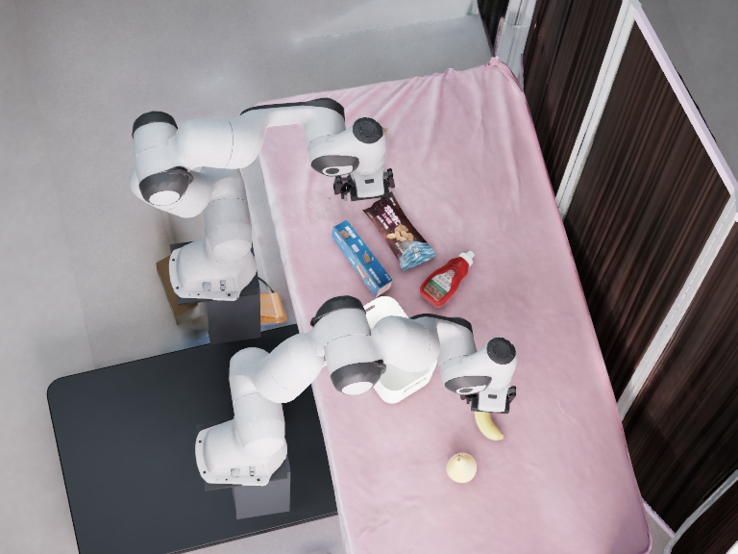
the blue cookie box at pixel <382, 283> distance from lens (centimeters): 433
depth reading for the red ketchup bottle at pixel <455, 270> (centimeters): 438
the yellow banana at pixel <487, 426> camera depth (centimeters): 421
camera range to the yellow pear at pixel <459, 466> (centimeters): 410
